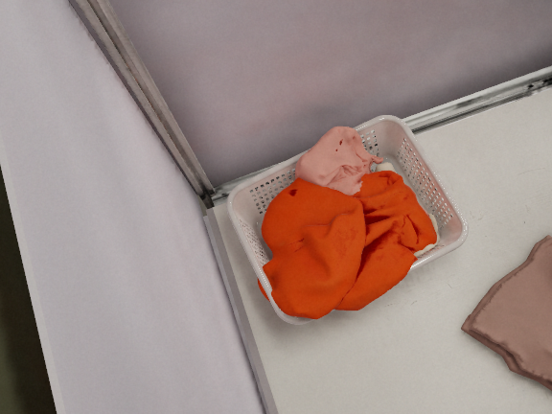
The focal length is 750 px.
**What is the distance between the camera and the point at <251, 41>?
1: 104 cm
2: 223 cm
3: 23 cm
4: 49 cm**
1

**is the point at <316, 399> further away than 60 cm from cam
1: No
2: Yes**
2

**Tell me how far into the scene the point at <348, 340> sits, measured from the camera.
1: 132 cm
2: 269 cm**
1

